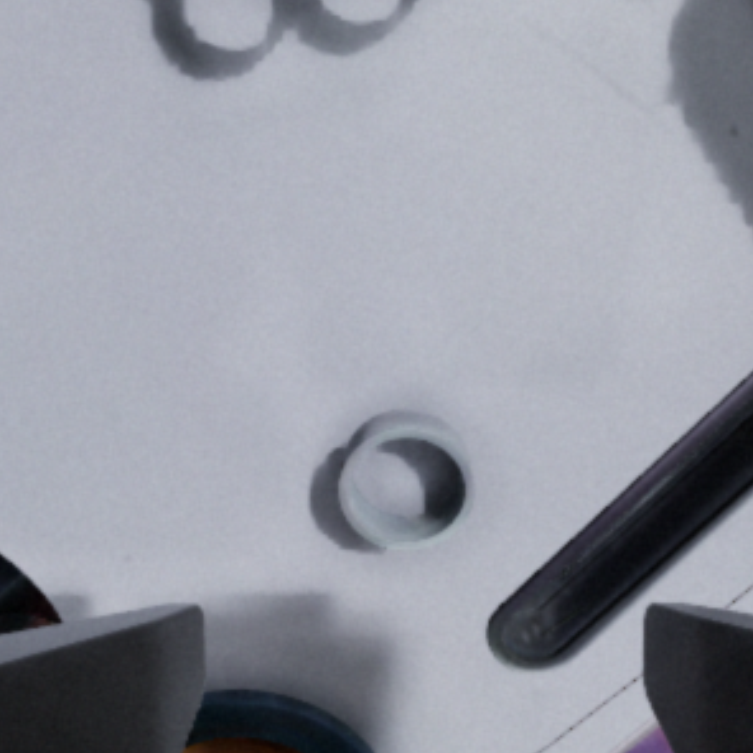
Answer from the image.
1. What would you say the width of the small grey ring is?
I'd put it at 0.027 m.
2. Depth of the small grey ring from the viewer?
About 0.132 m from the camera.
